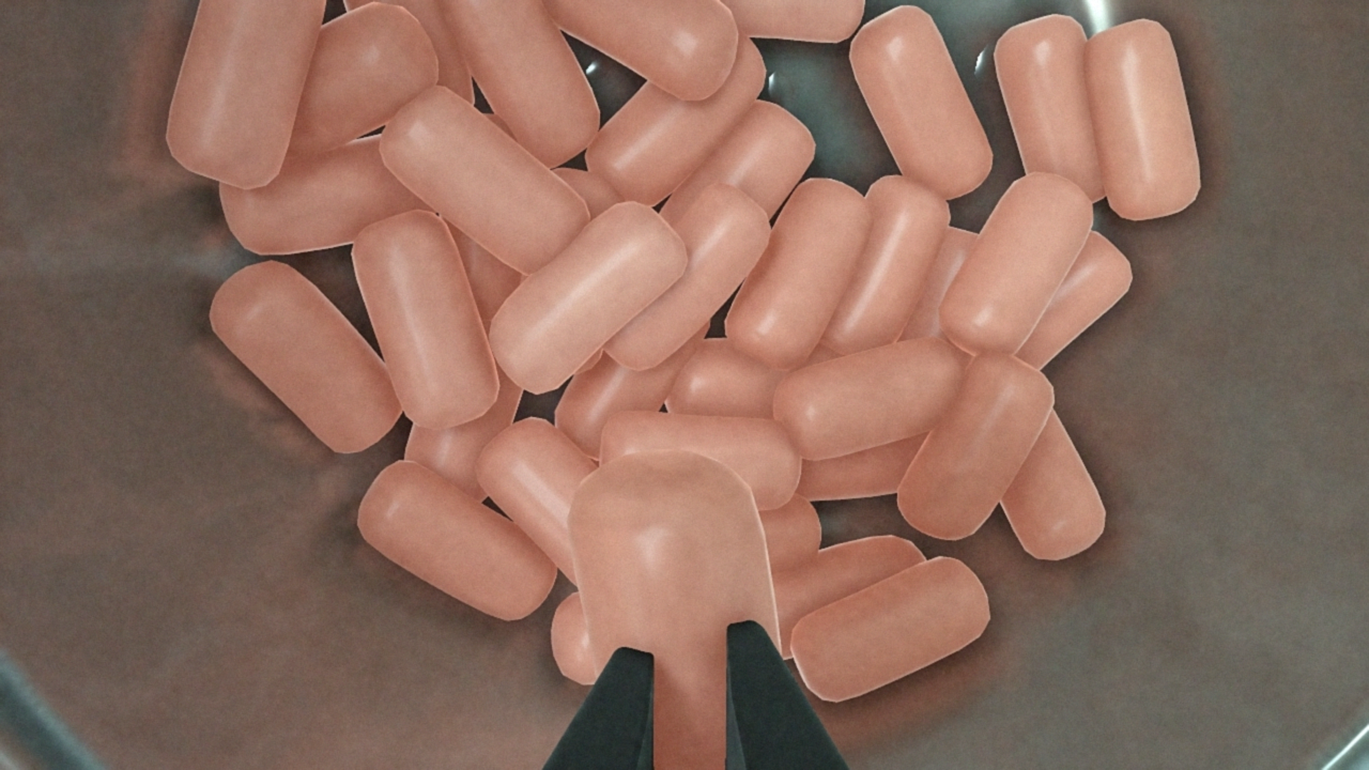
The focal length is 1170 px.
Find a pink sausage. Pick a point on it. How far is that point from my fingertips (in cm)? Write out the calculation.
Where the fingertips would meet: at (690, 677), depth ≈ 11.5 cm
Pink sausage: at (1146, 87), depth ≈ 23.0 cm
Forward = object depth - fingertip depth = 23.0 - 11.5 = 11.5 cm
Right of the fingertips ≈ 9.0 cm
Down from the fingertips ≈ -8.7 cm
Distance = √(forward² + right² + down²) = √(11.5² + 9.0² + (-8.7)²) = 17.0 cm
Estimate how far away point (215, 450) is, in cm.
20.1
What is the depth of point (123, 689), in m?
0.16
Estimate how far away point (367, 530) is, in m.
0.22
